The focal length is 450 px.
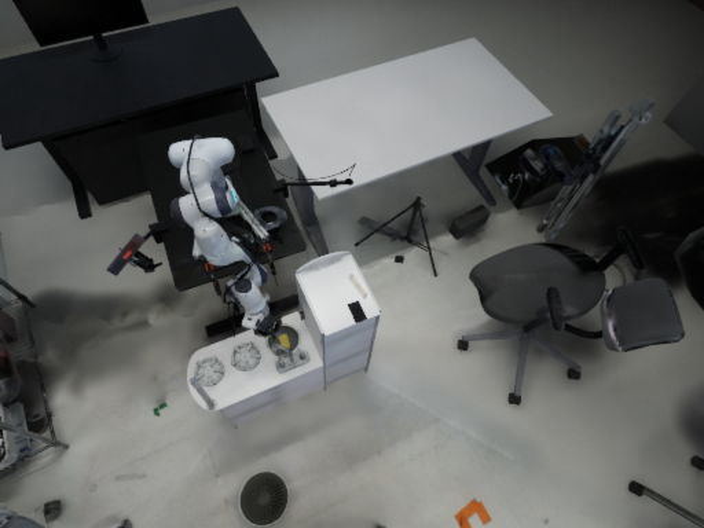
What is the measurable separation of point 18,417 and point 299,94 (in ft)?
7.166

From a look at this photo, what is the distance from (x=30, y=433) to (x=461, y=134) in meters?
2.520

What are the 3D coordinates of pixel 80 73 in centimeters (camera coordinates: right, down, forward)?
(-157.1, -110.2, 262.2)

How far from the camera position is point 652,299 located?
1.751 m

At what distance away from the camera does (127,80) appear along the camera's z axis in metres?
2.607

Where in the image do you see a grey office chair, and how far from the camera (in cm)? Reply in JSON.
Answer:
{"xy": [545, 283], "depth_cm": 226.0}

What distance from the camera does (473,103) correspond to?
260.2 cm

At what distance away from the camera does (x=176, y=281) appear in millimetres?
1990

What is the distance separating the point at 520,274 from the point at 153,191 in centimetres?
187.5

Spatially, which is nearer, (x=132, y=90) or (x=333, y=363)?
(x=333, y=363)

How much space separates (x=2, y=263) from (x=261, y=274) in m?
1.957

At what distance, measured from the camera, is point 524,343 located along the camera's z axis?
2.514 m

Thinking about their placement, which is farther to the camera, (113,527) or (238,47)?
(238,47)

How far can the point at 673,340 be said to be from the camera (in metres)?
1.636

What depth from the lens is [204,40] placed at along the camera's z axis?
2823mm

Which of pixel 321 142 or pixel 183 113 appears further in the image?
pixel 183 113

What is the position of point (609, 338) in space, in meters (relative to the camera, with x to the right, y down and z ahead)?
(1.148, 0.334, 2.019)

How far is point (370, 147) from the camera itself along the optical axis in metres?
2.394
